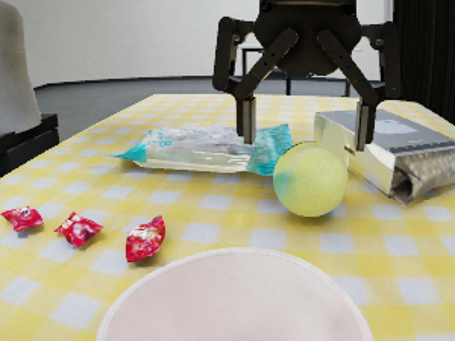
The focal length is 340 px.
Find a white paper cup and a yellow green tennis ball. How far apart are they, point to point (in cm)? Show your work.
White paper cup: pixel (308, 319), depth ≈ 10.7 cm
Yellow green tennis ball: pixel (314, 178), depth ≈ 25.7 cm
Gap in the image plane ≈ 5.2 cm
Depth gap = 25.7 - 10.7 = 15.0 cm
Straight-line distance = sqrt(gap in the image plane^2 + depth gap^2) = sqrt(5.2^2 + 15.0^2) = 15.9 cm
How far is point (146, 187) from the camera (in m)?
0.352
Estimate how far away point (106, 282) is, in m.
0.208
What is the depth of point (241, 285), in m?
0.118
